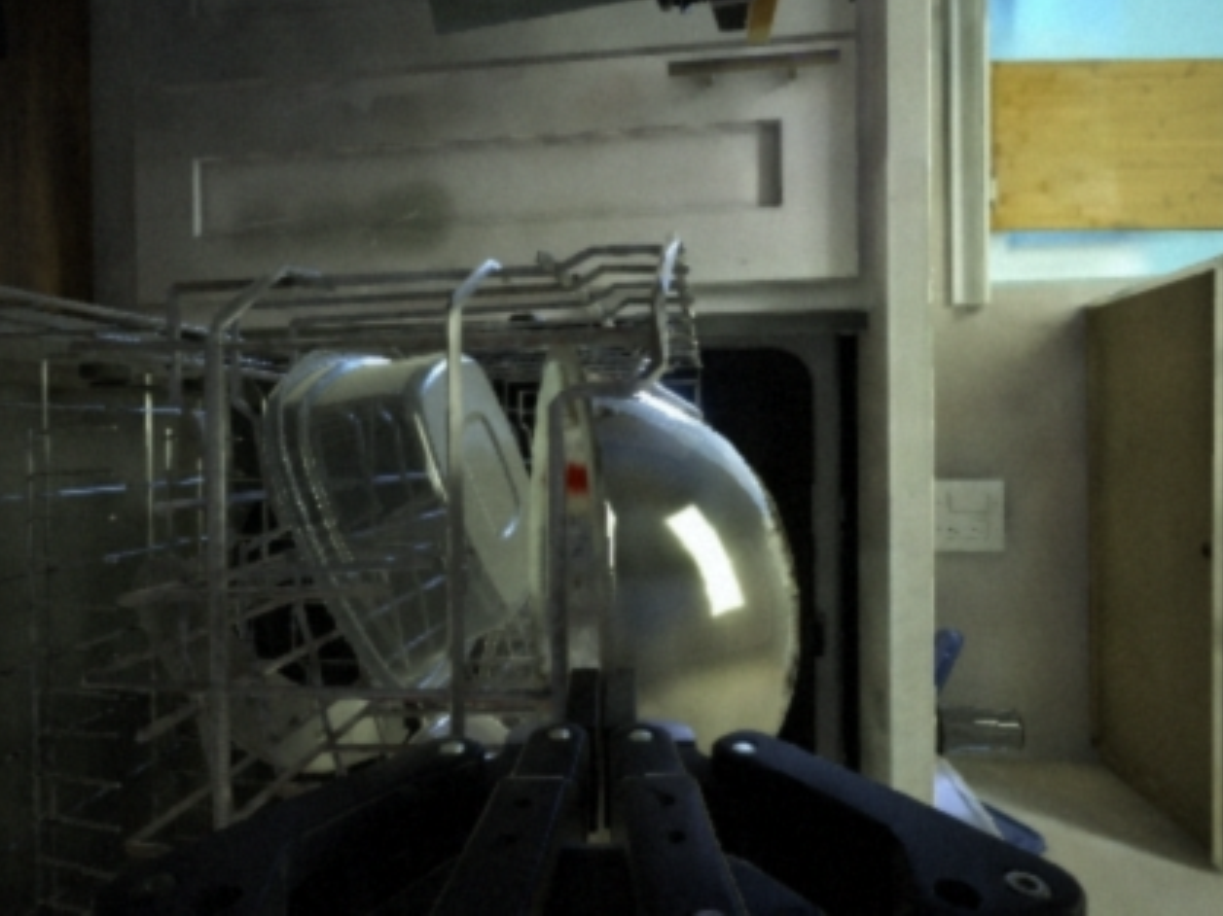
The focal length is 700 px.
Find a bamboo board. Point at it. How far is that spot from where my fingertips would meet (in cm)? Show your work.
Where the fingertips would meet: at (604, 708), depth ≈ 17.7 cm
Bamboo board: at (1177, 170), depth ≈ 123.0 cm
Forward = object depth - fingertip depth = 123.0 - 17.7 = 105.3 cm
Right of the fingertips ≈ 99.6 cm
Down from the fingertips ≈ -55.9 cm
Total distance = √(forward² + right² + down²) = √(105.3² + 99.6² + (-55.9)²) = 155.3 cm
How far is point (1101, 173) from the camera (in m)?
1.23
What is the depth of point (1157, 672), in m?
1.04
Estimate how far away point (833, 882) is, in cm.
10.8
